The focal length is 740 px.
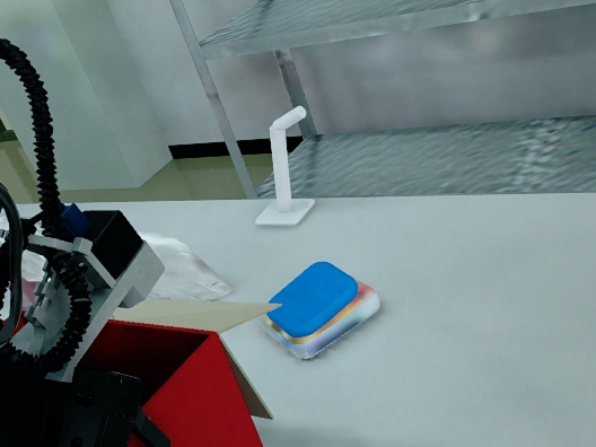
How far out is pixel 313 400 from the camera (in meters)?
0.777

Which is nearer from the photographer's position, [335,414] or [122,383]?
[122,383]

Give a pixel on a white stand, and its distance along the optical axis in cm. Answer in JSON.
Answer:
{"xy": [278, 208], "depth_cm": 114.5}

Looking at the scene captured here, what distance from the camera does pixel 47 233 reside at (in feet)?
1.167

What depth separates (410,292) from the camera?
88.3 cm

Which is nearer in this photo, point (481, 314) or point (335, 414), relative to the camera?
point (335, 414)

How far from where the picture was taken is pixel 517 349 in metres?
0.745

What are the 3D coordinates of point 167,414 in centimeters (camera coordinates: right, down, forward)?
(-7.6, 11.1, 43.6)

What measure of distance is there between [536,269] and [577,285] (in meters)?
0.056

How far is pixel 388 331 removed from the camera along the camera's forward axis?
0.834 m

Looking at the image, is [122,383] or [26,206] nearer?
[122,383]

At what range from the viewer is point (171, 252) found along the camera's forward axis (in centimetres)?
100.8

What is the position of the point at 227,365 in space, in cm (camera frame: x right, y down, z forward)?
(-4.5, 9.1, 48.1)

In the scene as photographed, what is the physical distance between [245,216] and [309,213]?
0.119 meters

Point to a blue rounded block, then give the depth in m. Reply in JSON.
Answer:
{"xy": [301, 316], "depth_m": 0.837}

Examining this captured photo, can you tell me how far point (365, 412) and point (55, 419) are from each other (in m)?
0.446

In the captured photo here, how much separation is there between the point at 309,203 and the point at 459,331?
40.9cm

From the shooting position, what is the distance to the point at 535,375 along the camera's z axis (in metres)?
0.708

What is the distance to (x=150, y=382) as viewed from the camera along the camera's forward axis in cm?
53.6
